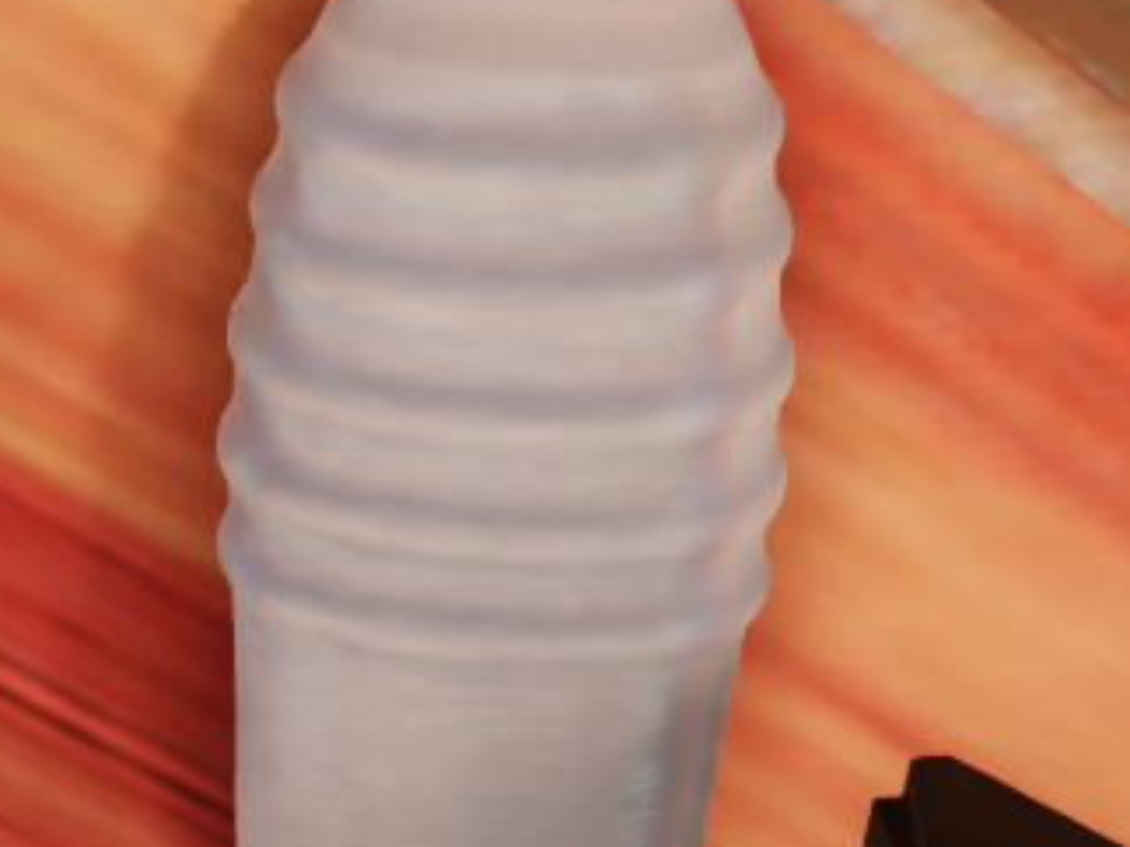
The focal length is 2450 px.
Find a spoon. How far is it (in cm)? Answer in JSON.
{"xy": [491, 551], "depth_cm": 10.4}
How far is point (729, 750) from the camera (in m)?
0.13
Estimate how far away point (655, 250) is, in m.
0.10
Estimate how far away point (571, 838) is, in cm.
11.2
